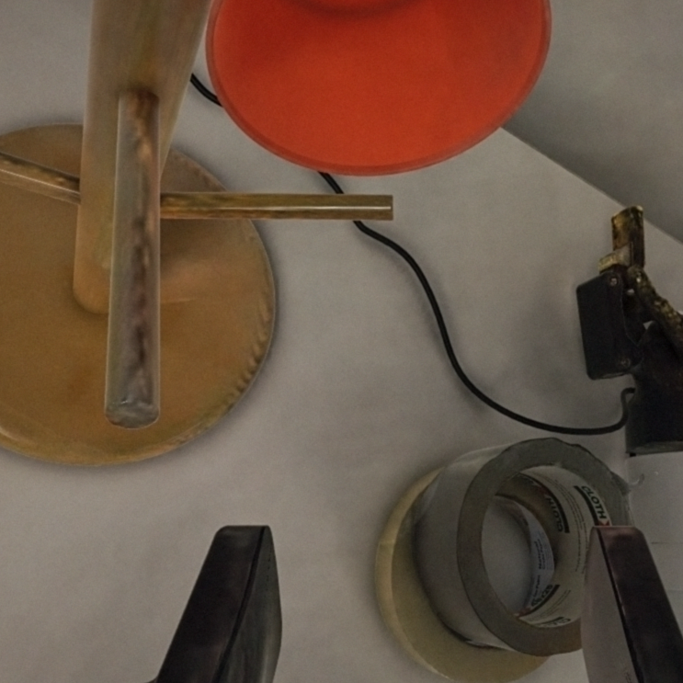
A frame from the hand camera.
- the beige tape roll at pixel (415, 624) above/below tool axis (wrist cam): Down by 0.211 meters
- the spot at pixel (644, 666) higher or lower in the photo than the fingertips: Lower
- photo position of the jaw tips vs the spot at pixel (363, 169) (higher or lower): Lower
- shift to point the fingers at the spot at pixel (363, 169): Left by 0.013 meters, up by 0.042 meters
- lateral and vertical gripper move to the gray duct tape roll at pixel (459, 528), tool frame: Right by 0.012 meters, down by 0.146 meters
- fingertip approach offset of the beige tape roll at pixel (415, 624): 0.204 meters
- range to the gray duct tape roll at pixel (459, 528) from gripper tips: 0.246 meters
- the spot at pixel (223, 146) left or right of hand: Left
